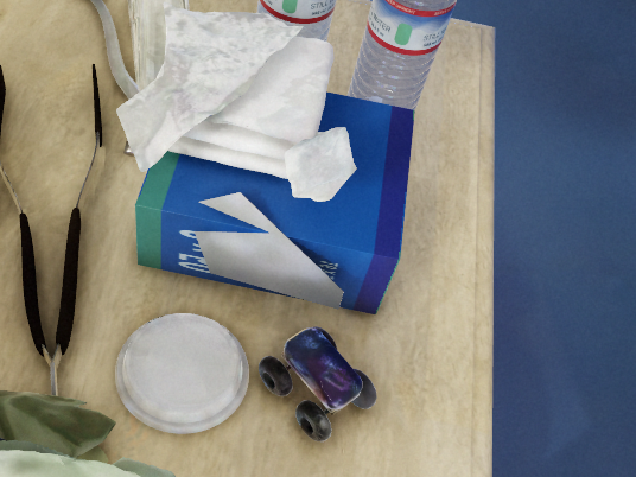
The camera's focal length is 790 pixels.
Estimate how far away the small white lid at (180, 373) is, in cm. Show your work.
Actual span ≈ 9.2 cm
Edges: (115, 373), (249, 373)
Apparent span = 249 - 115 = 134 px
Distance = focal length * actual span / apparent span = 790 * 9.2 / 134 = 54.2 cm
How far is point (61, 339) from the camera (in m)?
0.531
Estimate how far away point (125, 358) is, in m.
0.537
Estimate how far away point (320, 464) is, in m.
0.528
